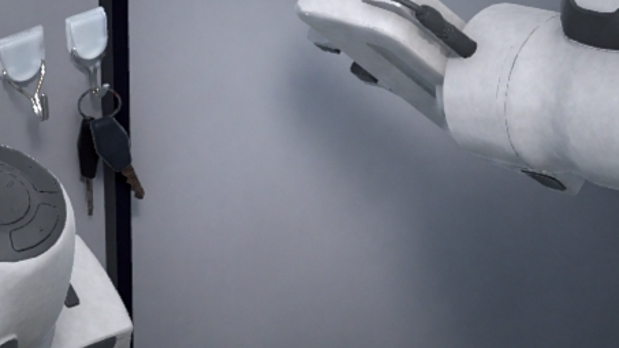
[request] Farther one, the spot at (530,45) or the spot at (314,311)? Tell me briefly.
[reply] The farther one is the spot at (314,311).
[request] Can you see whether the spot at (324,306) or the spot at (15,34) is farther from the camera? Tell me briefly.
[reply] The spot at (324,306) sits farther back.
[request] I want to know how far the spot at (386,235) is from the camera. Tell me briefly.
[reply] Estimated at 1.8 m.
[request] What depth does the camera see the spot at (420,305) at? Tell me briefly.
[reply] About 1.9 m from the camera.
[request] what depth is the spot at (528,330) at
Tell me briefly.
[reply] I'd say 2.0 m.
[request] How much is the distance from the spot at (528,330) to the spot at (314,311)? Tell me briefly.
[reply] Looks like 0.2 m.
